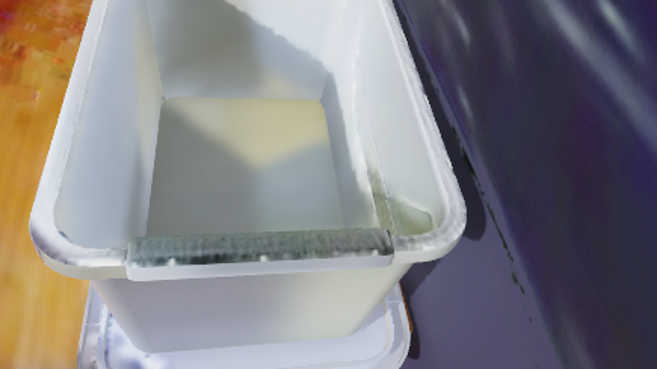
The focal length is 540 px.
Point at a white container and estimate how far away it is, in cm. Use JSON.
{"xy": [198, 209], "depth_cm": 34.6}
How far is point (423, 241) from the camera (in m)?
0.21
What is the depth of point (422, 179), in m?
0.25
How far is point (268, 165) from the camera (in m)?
0.38
